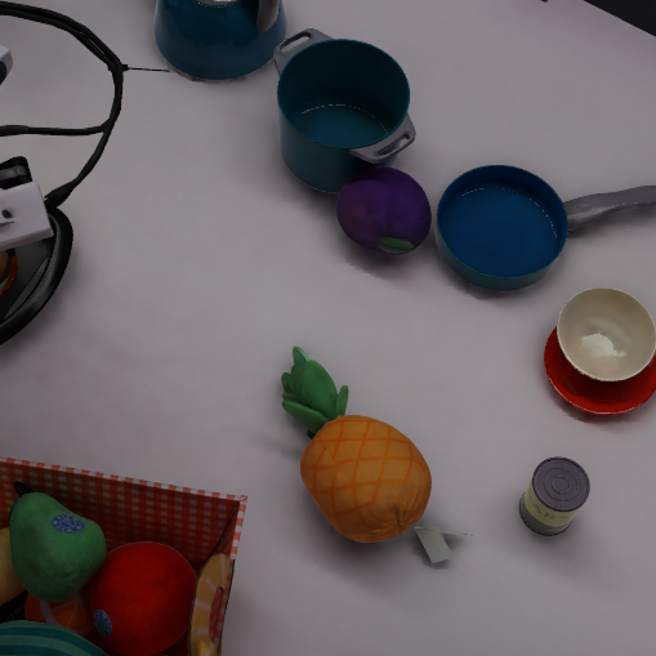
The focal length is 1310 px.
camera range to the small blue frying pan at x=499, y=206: 1159 mm.
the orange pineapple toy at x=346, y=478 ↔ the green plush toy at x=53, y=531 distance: 213 mm.
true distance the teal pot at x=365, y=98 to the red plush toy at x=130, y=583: 508 mm.
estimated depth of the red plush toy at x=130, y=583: 913 mm.
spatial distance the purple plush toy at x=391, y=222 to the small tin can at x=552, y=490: 263 mm.
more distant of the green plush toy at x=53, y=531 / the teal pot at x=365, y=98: The teal pot.
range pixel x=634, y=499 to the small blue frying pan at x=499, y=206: 285 mm.
